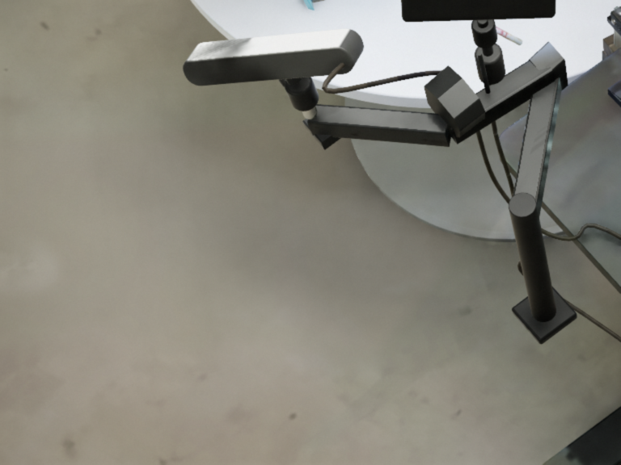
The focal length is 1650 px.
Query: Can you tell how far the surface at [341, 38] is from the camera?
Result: Somewhere near 1.47 meters.
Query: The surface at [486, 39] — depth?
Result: Maybe 1.50 meters.
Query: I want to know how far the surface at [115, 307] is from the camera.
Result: It's about 2.84 meters away.
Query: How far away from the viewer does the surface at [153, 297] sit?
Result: Somewhere near 2.84 meters.
